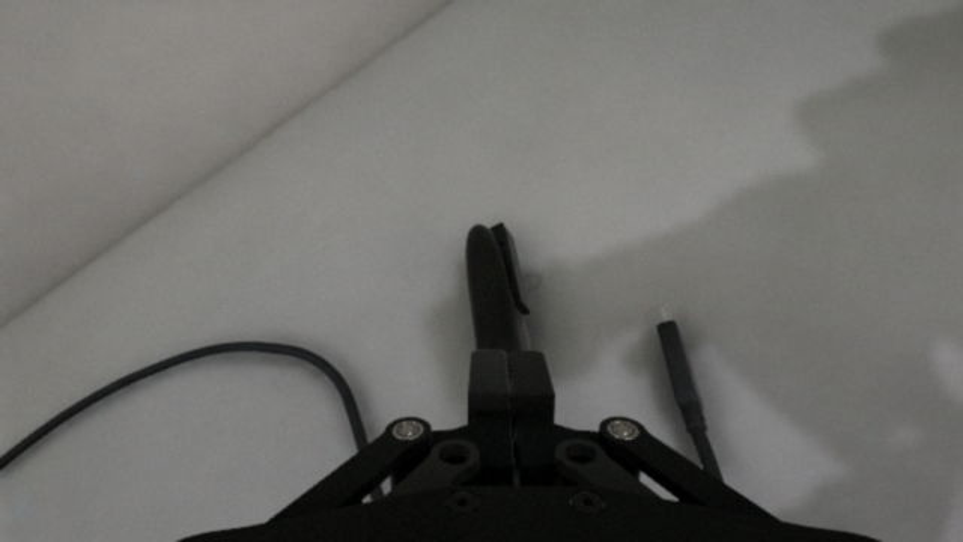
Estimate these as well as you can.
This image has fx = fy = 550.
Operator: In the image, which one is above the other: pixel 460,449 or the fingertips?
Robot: The fingertips
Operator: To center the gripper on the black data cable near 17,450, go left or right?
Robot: Left
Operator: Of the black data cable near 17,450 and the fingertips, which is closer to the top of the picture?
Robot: The fingertips
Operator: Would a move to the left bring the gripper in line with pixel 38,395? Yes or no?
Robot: Yes
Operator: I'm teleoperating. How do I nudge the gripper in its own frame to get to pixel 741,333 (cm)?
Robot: Right by 8.5 centimetres, then down by 2.0 centimetres, then forward by 6.6 centimetres
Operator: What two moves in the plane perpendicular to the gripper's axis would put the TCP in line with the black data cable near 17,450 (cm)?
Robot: Left by 21.7 centimetres, then down by 9.6 centimetres
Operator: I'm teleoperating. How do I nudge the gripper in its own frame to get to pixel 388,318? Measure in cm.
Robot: Left by 4.6 centimetres, then down by 3.6 centimetres, then forward by 11.6 centimetres
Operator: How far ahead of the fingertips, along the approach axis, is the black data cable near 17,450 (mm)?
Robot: 103 millimetres
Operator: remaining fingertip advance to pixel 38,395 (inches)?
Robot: 5.3 inches
